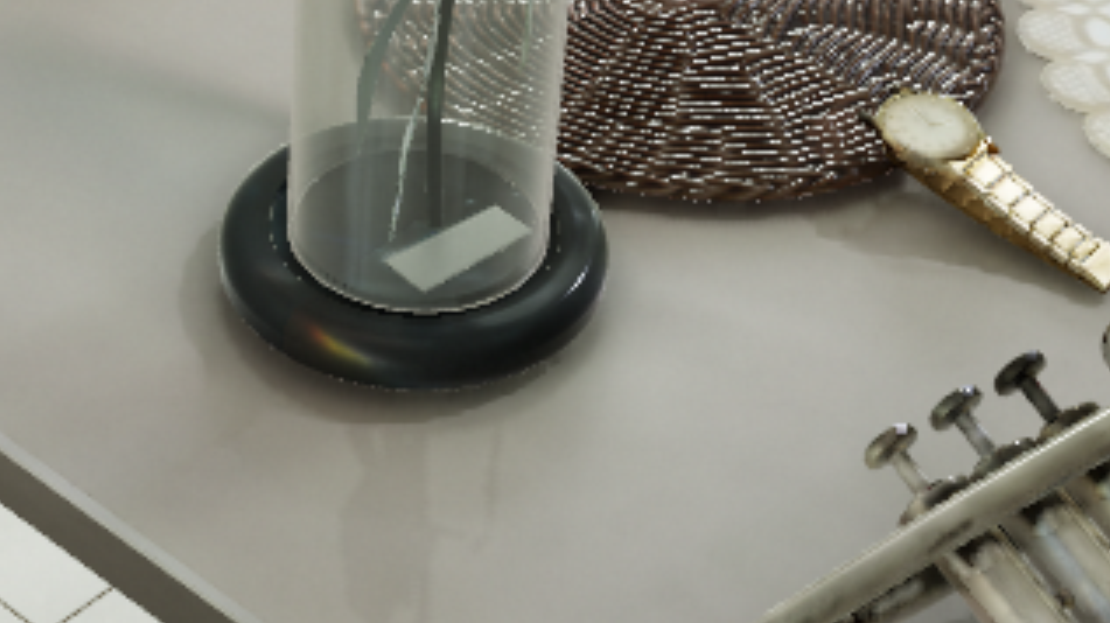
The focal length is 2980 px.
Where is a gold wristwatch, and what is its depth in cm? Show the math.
Position in the image: (915, 117)
Edges: (890, 98), (1099, 293)
Span in the image = √((1099 − 890)² + (293 − 98)²) = 286 px
Actual span ≈ 10.0 cm
Depth = focal length × actual span / span in the image = 2980 × 10.0 / 286 = 104.2 cm
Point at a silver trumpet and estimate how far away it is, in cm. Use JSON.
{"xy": [1048, 481], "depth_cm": 84.6}
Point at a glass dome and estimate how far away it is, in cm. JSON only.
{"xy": [411, 362], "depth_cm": 96.4}
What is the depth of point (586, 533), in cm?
92.3
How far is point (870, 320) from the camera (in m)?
1.010
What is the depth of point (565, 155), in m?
1.070
